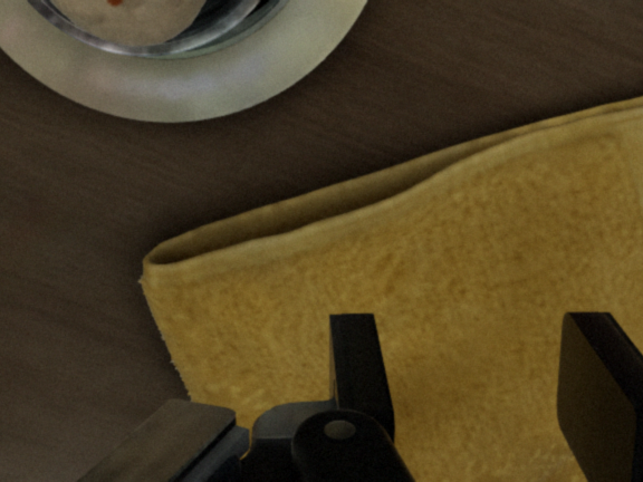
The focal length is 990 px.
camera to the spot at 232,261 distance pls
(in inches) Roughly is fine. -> Its depth is about 11in.
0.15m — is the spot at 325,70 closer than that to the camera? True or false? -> False.
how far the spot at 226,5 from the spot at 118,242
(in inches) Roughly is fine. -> About 4in, straight-line.
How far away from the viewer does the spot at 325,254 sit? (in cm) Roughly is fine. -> Approximately 28cm.
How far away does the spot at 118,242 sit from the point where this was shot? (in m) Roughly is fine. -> Estimated at 0.30m.
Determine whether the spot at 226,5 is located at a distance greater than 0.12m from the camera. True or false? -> True.
